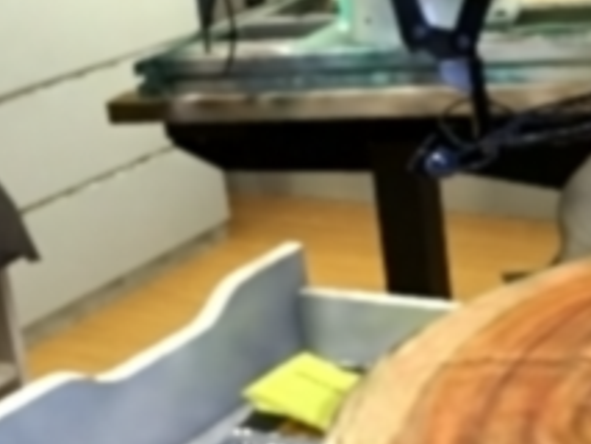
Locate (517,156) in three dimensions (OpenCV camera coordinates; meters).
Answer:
(0.217, -0.064, 1.266)

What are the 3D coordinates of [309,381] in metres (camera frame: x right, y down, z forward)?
(0.010, 0.112, 0.929)

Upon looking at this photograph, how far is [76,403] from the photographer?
0.84 meters

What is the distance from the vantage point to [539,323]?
49.8 cm

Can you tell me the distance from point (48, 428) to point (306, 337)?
259 mm

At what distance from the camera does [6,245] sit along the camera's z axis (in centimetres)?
184.4

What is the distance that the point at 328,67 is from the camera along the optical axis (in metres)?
1.29

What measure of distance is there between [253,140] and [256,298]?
442 millimetres

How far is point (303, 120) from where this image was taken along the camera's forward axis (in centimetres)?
135.9

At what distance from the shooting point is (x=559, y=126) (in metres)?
1.24

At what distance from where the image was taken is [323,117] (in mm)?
1296

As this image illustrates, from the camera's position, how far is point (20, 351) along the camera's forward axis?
77.05 inches

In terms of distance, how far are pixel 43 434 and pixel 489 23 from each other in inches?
25.94

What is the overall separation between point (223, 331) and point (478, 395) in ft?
1.66
